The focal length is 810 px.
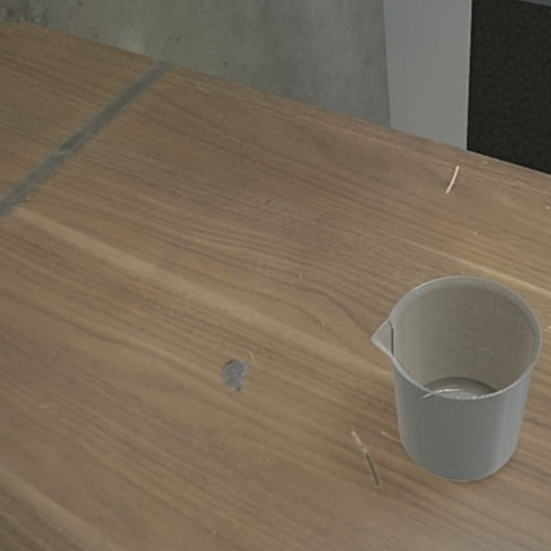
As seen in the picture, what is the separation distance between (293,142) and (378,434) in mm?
285

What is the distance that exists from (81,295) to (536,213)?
1.097 ft

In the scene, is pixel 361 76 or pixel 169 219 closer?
pixel 169 219

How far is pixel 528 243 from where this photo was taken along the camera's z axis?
560mm

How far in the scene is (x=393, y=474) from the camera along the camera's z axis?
1.508 ft

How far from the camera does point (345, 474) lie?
1.521ft

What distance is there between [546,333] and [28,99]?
0.525 meters

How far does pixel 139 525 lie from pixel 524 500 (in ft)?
0.706

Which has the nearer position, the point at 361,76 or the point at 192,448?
the point at 192,448

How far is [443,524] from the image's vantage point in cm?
43.5

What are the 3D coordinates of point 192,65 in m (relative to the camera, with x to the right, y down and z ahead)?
(-0.118, -0.298, 1.150)

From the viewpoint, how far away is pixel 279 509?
45.6cm

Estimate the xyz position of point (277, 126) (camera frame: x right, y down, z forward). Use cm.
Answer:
(0.2, -12.7, 68.9)

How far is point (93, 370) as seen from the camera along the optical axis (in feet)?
1.778

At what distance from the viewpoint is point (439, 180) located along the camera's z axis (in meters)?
0.615

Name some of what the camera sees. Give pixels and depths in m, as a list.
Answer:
- measuring cup (449, 382): 0.488 m

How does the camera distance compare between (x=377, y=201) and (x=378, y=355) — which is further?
(x=377, y=201)

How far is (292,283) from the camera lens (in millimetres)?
567
